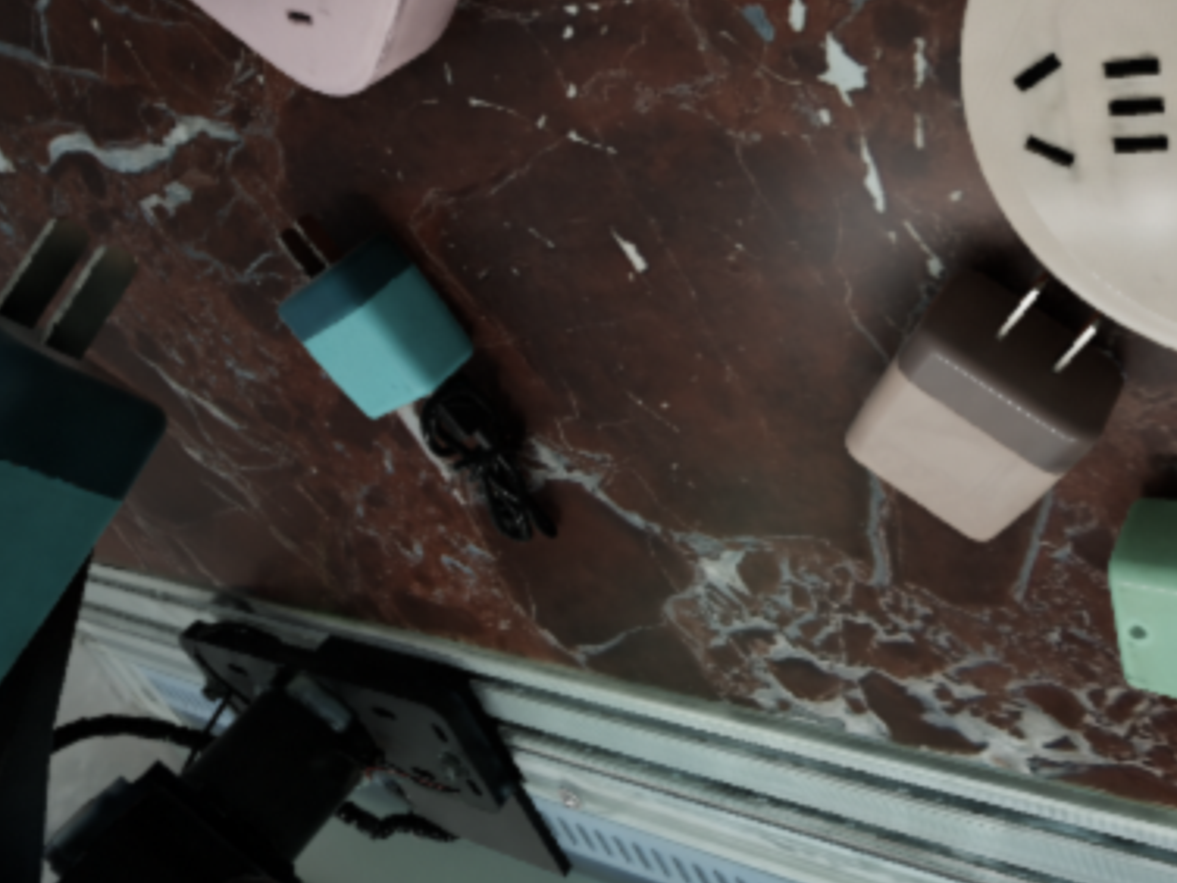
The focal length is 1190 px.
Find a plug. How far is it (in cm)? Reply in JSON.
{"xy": [987, 374], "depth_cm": 23.1}
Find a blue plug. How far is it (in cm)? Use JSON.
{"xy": [1, 396], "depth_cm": 14.3}
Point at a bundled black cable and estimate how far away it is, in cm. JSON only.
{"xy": [446, 399], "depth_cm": 35.2}
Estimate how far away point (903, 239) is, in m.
0.255
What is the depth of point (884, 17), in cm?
22.6
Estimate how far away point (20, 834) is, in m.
0.161
